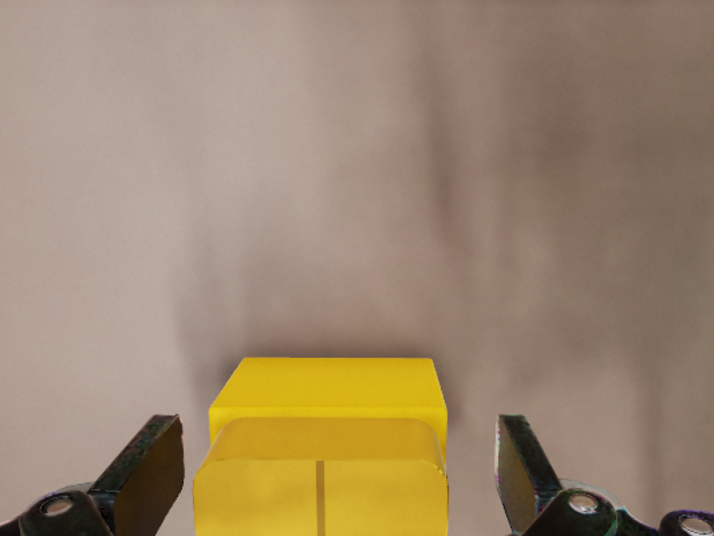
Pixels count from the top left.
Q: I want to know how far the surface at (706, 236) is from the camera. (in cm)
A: 16.9
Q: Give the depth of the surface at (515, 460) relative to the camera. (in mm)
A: 132
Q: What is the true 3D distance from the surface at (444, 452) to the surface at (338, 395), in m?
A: 0.032
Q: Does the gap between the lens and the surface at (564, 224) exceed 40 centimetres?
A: no
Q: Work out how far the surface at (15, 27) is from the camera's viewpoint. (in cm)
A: 16.4
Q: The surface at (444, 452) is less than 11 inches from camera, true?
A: yes
